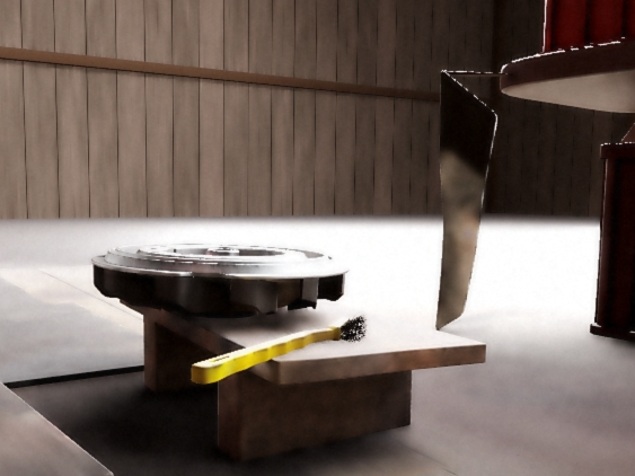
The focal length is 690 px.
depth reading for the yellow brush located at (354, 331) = 474 millimetres
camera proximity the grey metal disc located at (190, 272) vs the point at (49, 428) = the point at (49, 428)
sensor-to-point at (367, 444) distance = 506 millimetres
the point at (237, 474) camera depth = 445 millimetres
